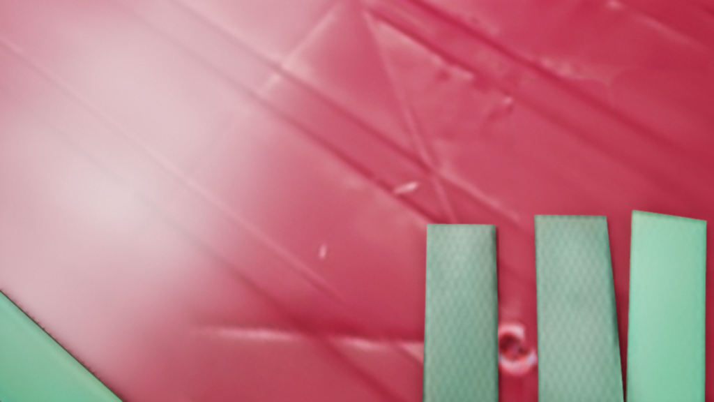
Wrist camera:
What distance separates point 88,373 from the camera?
It's about 12.1 centimeters away.

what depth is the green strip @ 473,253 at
Somewhere near 12.2 centimeters.

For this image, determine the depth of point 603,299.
Estimated at 11.7 centimeters.

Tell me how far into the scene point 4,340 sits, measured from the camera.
Somewhere near 12.4 centimeters.

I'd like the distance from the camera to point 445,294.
12.0 centimeters from the camera.

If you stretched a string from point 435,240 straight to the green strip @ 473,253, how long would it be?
Estimated: 0.9 centimeters.

